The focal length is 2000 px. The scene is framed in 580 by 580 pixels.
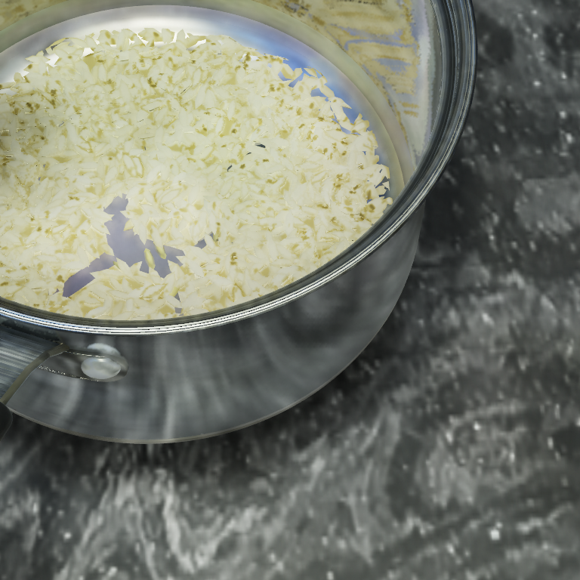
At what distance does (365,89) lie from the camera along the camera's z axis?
0.61 meters

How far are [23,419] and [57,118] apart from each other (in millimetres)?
99

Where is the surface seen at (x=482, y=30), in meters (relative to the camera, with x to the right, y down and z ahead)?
(0.062, -0.084, 0.647)

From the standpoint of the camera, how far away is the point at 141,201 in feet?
1.97

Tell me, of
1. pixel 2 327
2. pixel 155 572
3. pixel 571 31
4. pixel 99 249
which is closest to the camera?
pixel 2 327

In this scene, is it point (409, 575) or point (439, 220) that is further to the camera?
point (439, 220)

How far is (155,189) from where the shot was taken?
1.984 ft

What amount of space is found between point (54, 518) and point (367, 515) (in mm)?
88

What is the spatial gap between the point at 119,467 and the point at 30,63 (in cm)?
13.8

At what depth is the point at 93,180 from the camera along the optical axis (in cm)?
60.5

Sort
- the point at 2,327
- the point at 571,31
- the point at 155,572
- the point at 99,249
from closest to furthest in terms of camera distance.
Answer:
the point at 2,327 → the point at 155,572 → the point at 99,249 → the point at 571,31

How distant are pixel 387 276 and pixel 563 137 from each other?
114 mm

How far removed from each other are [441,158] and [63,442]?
0.15 m

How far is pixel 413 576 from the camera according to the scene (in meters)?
0.56

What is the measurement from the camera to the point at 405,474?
1.870ft

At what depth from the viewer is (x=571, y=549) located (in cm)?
55.9

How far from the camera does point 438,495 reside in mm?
567

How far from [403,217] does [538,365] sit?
0.11m

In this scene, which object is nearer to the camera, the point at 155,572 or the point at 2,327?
the point at 2,327

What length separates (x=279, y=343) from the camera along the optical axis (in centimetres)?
51.8

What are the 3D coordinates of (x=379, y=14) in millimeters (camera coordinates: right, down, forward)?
(26, -80, 584)

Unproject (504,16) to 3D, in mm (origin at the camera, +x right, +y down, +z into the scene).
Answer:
(69, -89, 650)

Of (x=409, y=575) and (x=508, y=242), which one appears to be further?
(x=508, y=242)
